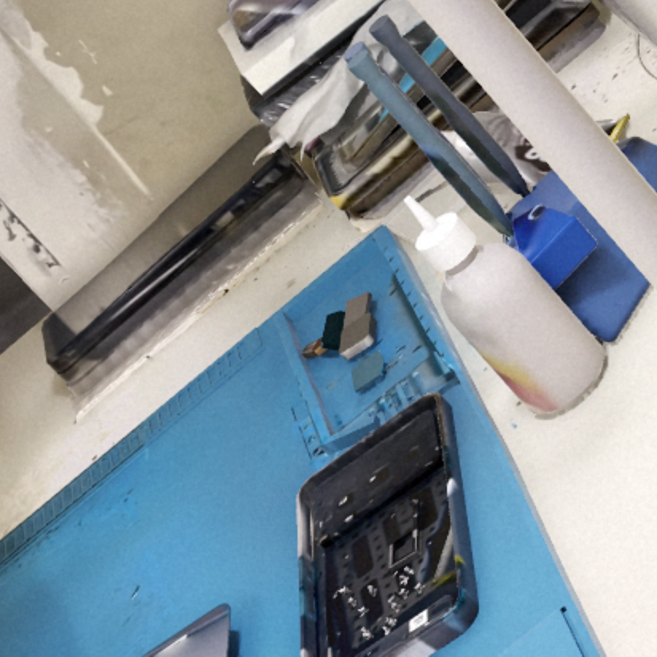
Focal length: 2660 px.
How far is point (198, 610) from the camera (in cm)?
111.9
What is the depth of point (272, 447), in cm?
118.6
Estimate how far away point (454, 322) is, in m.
1.024
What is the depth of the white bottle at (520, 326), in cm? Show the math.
Real size: about 7.2 cm
Opposite edges: (463, 261), (581, 397)
Size in the image = sqrt((581 - 463)^2 + (397 - 261)^2) = 180 px
Depth = focal length * real size / size in the image = 2660 * 7.2 / 180 = 106.4 cm
